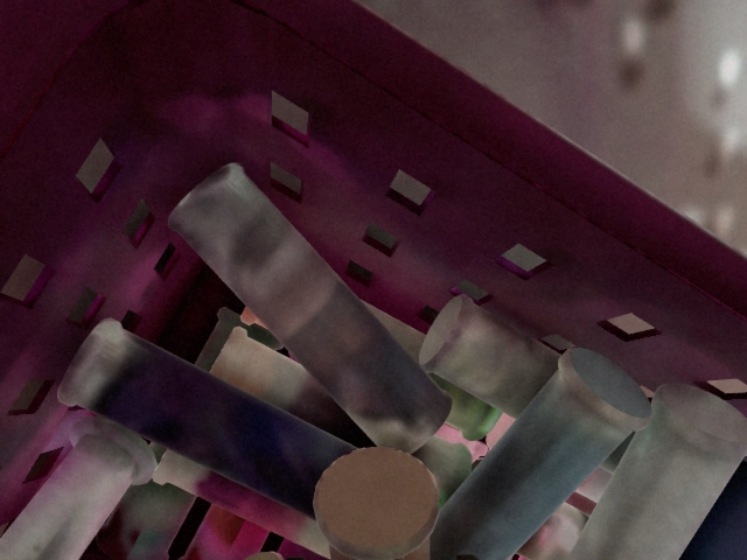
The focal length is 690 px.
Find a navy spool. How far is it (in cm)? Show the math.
Location: (145, 382)
Edge pixels: (186, 458), (227, 381)
Size in pixels = √((227 − 186)² + (458 − 381)²) = 87 px
True size ≈ 1.4 cm
Depth = focal length × true size / size in pixels = 690 × 1.4 / 87 = 11.1 cm
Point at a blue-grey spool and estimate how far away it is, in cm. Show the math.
Location: (606, 411)
Edge pixels: (500, 438), (563, 501)
Size in pixels = √((563 − 500)² + (501 − 438)²) = 89 px
True size ≈ 1.4 cm
Depth = focal length × true size / size in pixels = 690 × 1.4 / 89 = 10.9 cm
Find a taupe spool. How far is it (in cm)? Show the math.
Location: (235, 214)
Edge pixels: (196, 186), (432, 436)
Size in pixels = √((432 − 196)² + (436 − 186)²) = 344 px
True size ≈ 5.7 cm
Depth = focal length × true size / size in pixels = 690 × 5.7 / 344 = 11.4 cm
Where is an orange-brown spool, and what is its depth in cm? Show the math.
Location: (389, 495)
Edge pixels: (312, 503), (438, 503)
Size in pixels = 438 − 312 = 126 px
True size ≈ 1.8 cm
Depth = focal length × true size / size in pixels = 690 × 1.8 / 126 = 9.9 cm
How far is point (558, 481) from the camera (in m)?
0.11
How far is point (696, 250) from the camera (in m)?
0.09
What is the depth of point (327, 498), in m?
0.10
